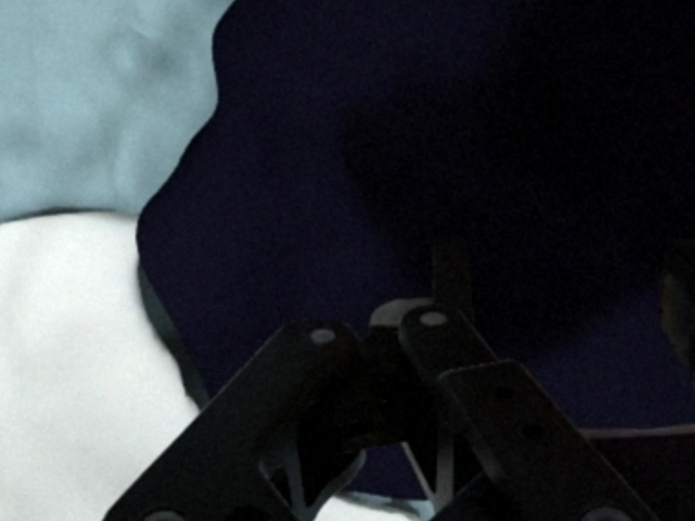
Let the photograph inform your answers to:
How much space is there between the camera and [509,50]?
0.530ft

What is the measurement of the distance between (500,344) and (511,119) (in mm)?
68

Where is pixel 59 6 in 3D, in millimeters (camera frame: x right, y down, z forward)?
(-118, -98, 261)

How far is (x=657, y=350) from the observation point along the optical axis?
0.20 metres

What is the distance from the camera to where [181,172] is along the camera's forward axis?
9.74 inches

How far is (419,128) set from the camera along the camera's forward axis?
0.16 m

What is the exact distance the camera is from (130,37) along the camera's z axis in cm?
25.6

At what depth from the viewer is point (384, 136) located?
165 millimetres

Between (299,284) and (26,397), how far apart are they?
0.533 feet

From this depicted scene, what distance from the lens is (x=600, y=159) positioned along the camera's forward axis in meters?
0.17

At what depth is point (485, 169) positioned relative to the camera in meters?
0.17

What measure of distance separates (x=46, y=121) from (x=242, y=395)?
0.747 ft

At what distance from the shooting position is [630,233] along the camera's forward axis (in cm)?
17.9

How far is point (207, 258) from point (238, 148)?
0.04m

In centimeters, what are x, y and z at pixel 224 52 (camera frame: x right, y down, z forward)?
(-3.8, -6.2, 20.8)

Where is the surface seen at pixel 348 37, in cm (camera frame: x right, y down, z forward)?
(0.0, -5.5, 17.3)
